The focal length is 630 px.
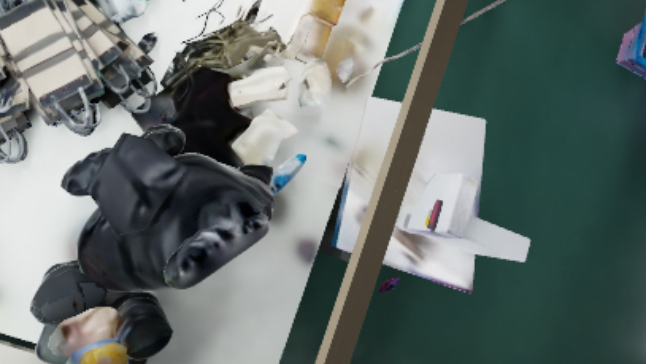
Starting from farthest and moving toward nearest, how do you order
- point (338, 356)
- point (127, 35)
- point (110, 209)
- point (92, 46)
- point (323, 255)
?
point (323, 255) > point (127, 35) > point (92, 46) > point (110, 209) > point (338, 356)

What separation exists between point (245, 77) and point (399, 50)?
1.294 m

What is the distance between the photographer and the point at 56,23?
6.670 ft

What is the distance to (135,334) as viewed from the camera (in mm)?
1922

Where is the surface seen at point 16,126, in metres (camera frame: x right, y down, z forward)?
(-0.979, -0.177, 1.964)

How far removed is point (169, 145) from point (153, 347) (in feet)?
2.035

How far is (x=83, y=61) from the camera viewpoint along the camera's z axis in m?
2.036

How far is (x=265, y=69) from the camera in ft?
7.528

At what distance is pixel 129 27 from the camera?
7.414ft

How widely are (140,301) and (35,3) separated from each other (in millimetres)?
1040

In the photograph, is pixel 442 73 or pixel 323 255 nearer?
pixel 442 73

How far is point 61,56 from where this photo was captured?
6.640 feet

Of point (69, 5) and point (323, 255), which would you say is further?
point (323, 255)

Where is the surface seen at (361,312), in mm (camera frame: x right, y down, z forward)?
(73, 252, 1270)

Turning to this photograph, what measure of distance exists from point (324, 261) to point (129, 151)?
4.981 ft

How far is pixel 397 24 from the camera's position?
3.376m

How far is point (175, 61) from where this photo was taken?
91.08 inches

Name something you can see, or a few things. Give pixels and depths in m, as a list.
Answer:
- beige bag panel (42, 42): 2.027 m
